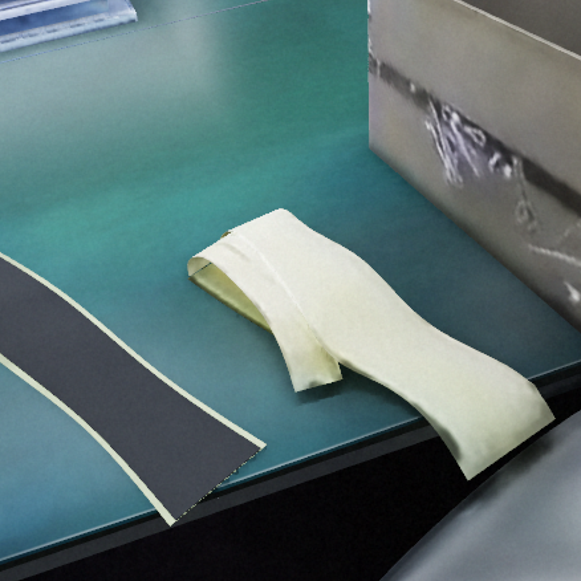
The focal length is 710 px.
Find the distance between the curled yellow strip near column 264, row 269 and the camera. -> 0.610 m
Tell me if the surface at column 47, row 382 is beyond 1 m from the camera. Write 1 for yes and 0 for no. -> 0
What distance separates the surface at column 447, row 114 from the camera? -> 0.646 m
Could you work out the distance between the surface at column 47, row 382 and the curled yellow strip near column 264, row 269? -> 0.204 m
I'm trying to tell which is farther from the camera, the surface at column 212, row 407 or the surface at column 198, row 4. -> The surface at column 198, row 4
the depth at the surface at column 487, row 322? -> 0.610 m
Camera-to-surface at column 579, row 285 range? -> 0.575 m
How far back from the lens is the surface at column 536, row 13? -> 0.799 m
